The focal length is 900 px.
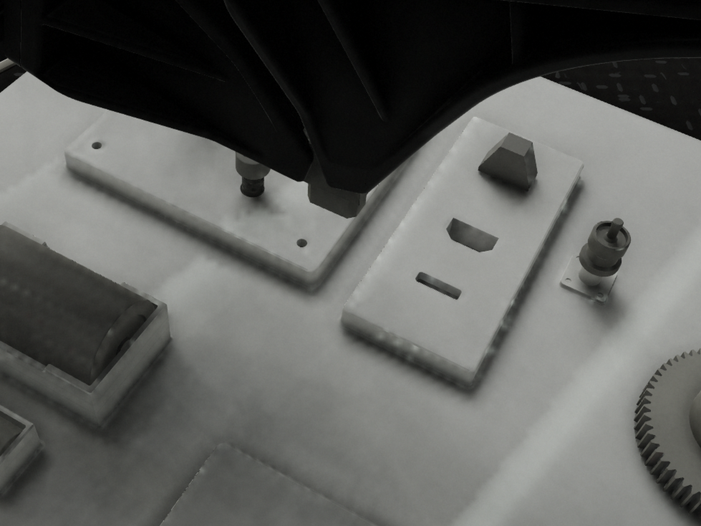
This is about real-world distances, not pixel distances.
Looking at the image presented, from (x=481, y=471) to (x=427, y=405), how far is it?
2.8cm

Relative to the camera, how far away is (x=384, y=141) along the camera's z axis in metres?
0.22

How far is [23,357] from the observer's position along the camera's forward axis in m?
0.27

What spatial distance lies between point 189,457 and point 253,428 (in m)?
0.02

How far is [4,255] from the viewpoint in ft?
0.91

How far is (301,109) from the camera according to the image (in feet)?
0.72

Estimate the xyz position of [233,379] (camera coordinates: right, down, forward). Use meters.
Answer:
(-0.038, 0.038, 0.297)

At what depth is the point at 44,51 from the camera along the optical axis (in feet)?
0.79

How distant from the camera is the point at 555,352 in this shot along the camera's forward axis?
31.5cm

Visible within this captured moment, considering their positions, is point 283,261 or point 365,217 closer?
point 283,261

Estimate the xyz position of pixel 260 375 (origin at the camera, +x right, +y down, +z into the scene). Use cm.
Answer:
(-3.0, 3.7, 29.9)

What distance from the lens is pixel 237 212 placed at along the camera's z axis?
0.33m

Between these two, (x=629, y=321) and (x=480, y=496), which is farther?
(x=629, y=321)

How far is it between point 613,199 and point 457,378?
4.47 inches

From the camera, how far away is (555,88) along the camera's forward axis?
40.5 centimetres

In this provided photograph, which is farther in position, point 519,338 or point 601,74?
point 601,74

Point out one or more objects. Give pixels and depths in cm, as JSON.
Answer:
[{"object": "grey block", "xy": [507, 162], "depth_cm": 34.6}, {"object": "small grey stepped cylinder", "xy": [613, 245], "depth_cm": 31.6}]

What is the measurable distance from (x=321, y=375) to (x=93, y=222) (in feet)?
0.34
